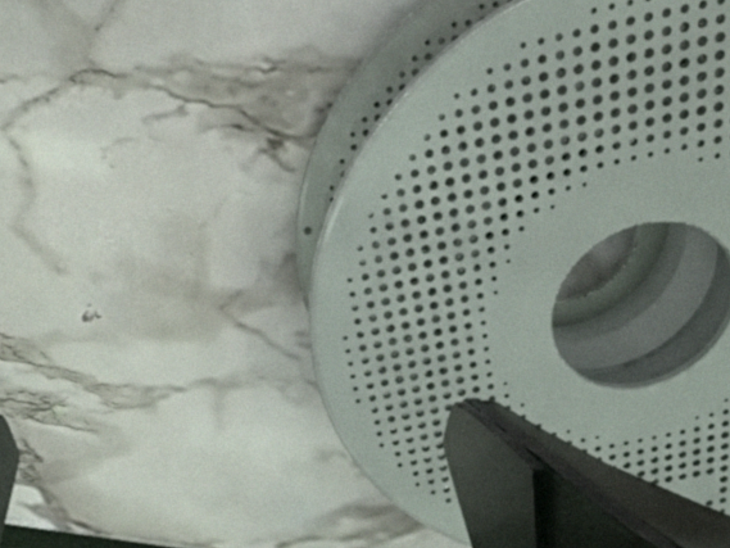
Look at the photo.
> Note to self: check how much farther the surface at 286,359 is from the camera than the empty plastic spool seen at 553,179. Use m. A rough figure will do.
~0.09 meters.
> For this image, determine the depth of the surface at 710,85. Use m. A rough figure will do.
~0.22 meters.
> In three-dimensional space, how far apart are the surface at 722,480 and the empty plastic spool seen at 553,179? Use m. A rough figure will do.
~0.13 meters.
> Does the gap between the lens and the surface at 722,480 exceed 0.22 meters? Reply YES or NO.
YES.
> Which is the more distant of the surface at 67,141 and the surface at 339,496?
The surface at 339,496.
